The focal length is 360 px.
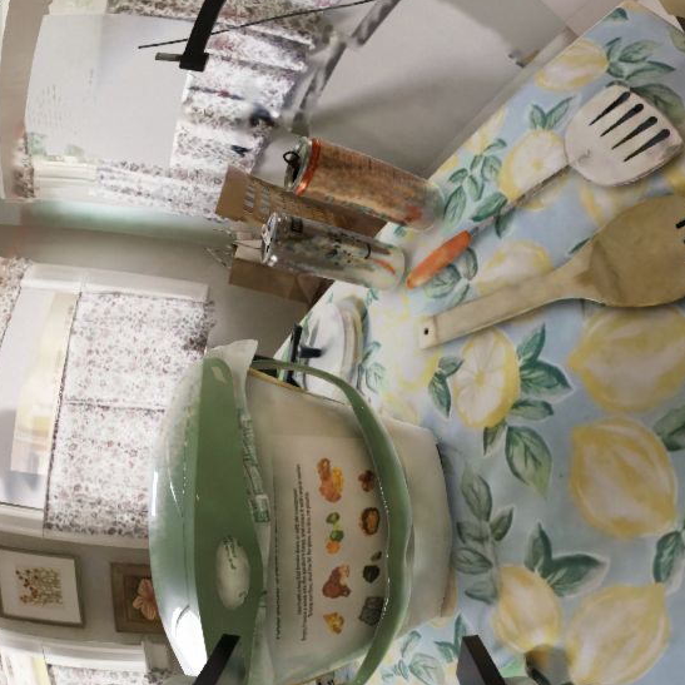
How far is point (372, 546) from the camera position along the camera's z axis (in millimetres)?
224

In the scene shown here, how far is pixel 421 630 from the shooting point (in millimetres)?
267

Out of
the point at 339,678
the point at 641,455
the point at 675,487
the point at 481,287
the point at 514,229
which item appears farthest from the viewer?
the point at 339,678

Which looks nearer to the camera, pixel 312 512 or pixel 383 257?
pixel 312 512

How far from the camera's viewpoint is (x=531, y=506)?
0.688 ft

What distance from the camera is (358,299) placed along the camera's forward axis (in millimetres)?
495

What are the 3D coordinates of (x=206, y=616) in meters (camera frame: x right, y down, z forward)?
(-0.078, 0.148, 0.150)

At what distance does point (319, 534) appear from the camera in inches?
8.23

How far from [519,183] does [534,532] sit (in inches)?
10.74

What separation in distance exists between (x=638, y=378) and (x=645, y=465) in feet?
0.16

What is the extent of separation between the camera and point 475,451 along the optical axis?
0.885 ft

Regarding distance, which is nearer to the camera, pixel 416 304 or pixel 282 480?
pixel 282 480

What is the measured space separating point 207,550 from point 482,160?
38.3cm

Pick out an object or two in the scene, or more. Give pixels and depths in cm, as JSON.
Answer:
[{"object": "wooden slotted spatula", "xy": [641, 272], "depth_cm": 16.1}, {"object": "tall silver can", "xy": [324, 259], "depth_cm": 36.1}, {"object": "slotted turner", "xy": [595, 153], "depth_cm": 19.3}]

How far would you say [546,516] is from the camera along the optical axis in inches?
7.71

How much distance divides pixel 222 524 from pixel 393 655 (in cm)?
29.6

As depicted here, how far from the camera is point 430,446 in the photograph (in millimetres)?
299

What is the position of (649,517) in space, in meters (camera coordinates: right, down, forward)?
(0.171, 0.091, 0.133)
